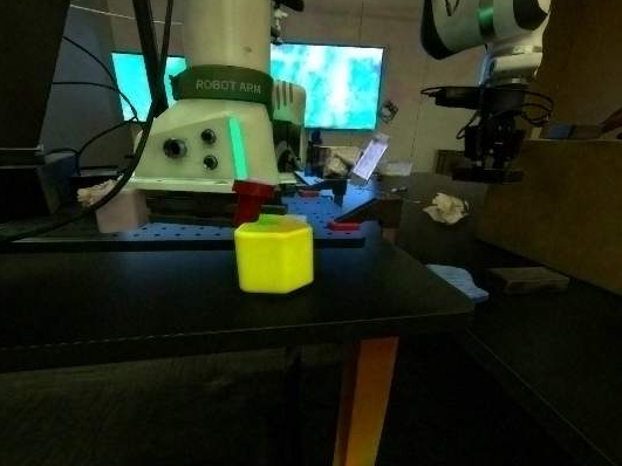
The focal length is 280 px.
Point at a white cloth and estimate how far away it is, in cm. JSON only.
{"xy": [453, 213], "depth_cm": 92.3}
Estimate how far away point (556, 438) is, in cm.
28.3
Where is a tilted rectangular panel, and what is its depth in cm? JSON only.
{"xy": [377, 152], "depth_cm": 143.9}
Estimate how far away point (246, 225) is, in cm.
23.3
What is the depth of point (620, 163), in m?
0.489
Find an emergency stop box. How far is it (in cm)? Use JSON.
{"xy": [271, 241], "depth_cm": 21.6}
